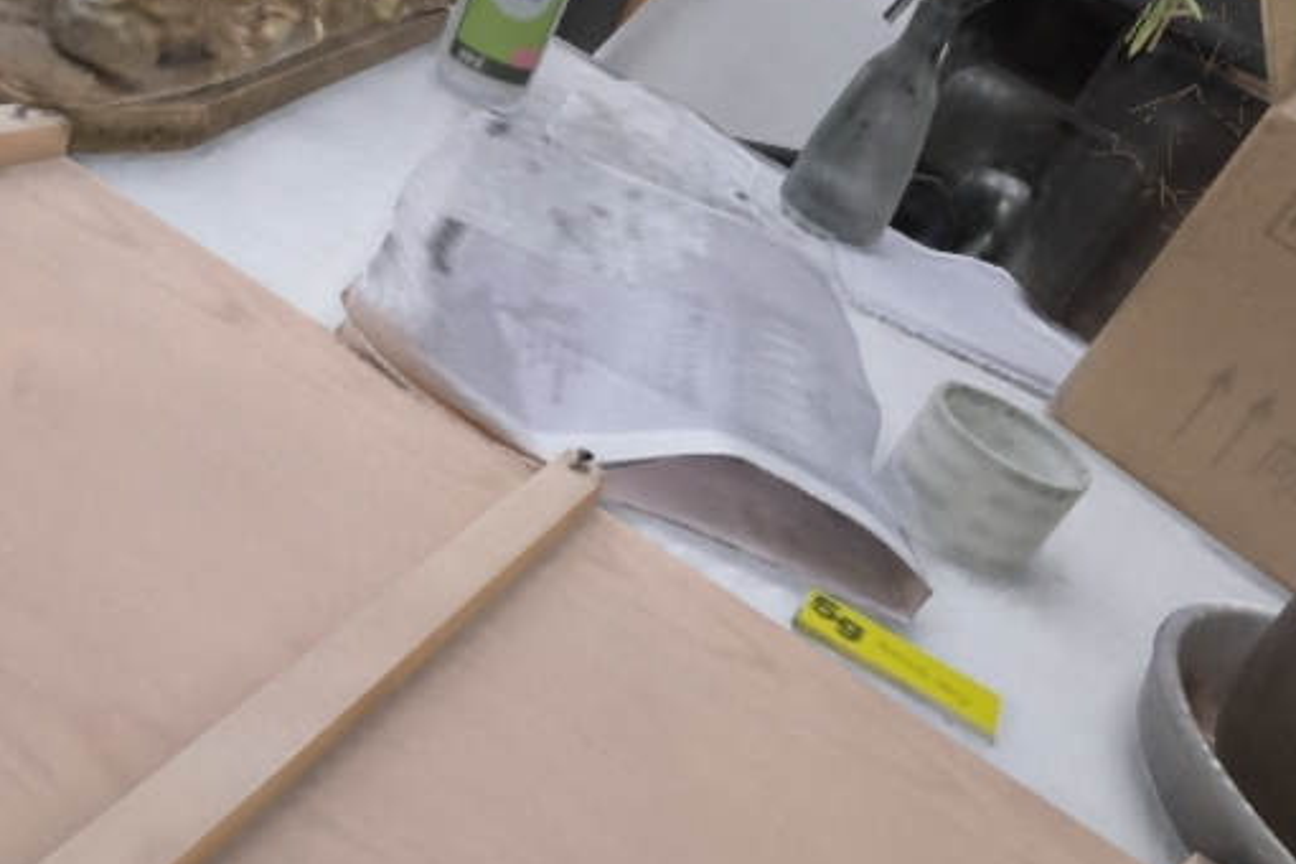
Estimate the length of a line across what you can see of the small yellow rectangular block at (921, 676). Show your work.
True size ~ 8.8 cm
Edge pixels: (800, 605), (998, 722)
Size in the image = sqrt((998 - 800)**2 + (722 - 605)**2) = 230 px
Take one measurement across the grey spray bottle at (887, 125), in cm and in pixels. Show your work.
True size ~ 6.7 cm
Edge pixels: (838, 97), (922, 145)
Size in the image = sqrt((922 - 838)**2 + (145 - 97)**2) = 97 px
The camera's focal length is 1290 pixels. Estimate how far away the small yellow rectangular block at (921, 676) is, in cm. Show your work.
Distance from the camera = focal length * true size / size in the image = 1290 * 8.8 / 230 = 49.4 cm
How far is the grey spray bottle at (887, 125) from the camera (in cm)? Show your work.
Distance from the camera = focal length * true size / size in the image = 1290 * 6.7 / 97 = 89.1 cm
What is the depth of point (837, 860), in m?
0.399
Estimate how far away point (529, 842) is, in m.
0.354
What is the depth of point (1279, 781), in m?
0.475
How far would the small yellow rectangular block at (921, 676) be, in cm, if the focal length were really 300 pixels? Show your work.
Distance from the camera = focal length * true size / size in the image = 300 * 8.8 / 230 = 11.5 cm
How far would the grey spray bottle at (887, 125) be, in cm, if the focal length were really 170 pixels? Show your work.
Distance from the camera = focal length * true size / size in the image = 170 * 6.7 / 97 = 11.7 cm
